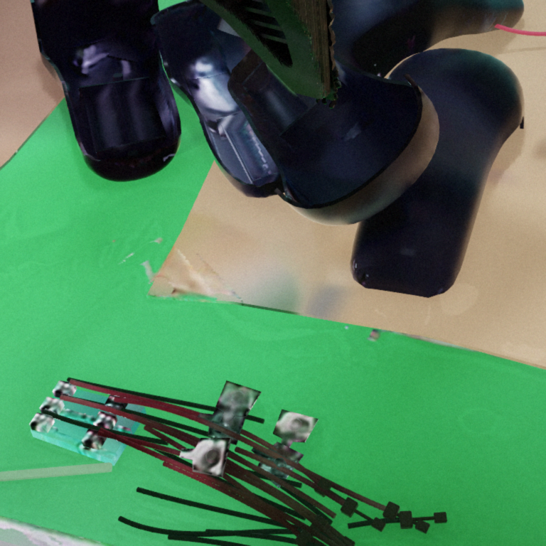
From where this photo was taken, how far away is the wired terminal sets located at 116,425? Tell me briefly.

That's 35.5 cm.

Is the spot at pixel 151,453 more distant from the camera than 14 cm? (yes/no)

yes

The spot at pixel 318,211 from the wired terminal sets located at 116,425, distance? Tell me briefly.

approx 10.8 cm

distance from camera to the spot at pixel 234,42? Tell me briefly.

The spot at pixel 234,42 sits about 52.3 cm away.

State how much farther from the camera the spot at pixel 154,88 is than the spot at pixel 318,211. Tell me briefly.

14.4 cm.

The spot at pixel 154,88 to the spot at pixel 371,417, how far? Tell me briefly.

Roughly 23.5 cm in a straight line.

camera to the spot at pixel 490,156 longer than camera to the spot at pixel 371,417? (yes/no)

yes

What is the depth value of the spot at pixel 414,106? Tell me briefly.

Roughly 40.3 cm from the viewpoint.

